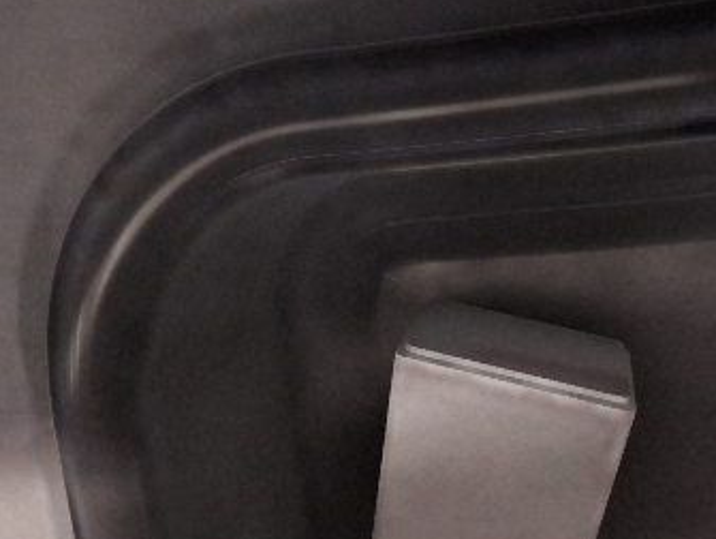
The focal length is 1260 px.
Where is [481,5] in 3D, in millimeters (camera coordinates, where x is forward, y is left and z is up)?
(160, -15, 33)

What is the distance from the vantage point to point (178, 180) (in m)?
0.16

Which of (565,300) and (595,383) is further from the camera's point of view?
(565,300)

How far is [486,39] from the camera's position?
0.15 metres

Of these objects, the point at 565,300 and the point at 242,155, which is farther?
the point at 565,300

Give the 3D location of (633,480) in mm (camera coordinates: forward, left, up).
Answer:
(225, -49, -38)

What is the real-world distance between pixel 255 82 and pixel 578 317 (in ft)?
0.29

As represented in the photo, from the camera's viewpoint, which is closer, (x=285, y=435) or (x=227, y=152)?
(x=227, y=152)

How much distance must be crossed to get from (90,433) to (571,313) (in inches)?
3.66

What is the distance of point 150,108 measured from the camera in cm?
17.1

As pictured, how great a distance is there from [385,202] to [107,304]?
7.1 cm

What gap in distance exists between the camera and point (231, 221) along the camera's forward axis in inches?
6.94

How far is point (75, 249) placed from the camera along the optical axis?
0.17 m

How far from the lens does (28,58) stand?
0.569ft

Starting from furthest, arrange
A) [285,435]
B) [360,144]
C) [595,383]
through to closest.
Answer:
[285,435] → [595,383] → [360,144]

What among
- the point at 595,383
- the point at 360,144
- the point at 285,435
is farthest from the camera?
the point at 285,435

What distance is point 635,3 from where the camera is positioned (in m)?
0.16

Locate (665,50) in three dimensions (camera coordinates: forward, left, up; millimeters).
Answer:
(149, -36, 25)

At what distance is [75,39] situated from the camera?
0.17 metres

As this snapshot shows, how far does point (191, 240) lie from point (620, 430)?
2.73 inches

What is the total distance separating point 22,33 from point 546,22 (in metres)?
0.07

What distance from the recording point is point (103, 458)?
17.1 cm

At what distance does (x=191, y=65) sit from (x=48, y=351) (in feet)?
0.14
